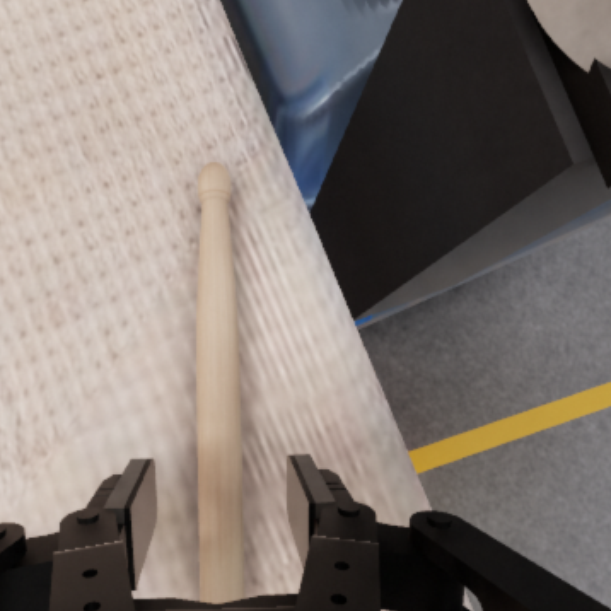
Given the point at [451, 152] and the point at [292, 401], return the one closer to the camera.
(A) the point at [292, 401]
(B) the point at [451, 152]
(A) the point at [292, 401]
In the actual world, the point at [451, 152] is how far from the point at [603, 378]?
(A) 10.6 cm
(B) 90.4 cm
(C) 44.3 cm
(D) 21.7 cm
(B) 90.4 cm
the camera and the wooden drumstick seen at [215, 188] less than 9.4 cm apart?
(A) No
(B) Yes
(A) No
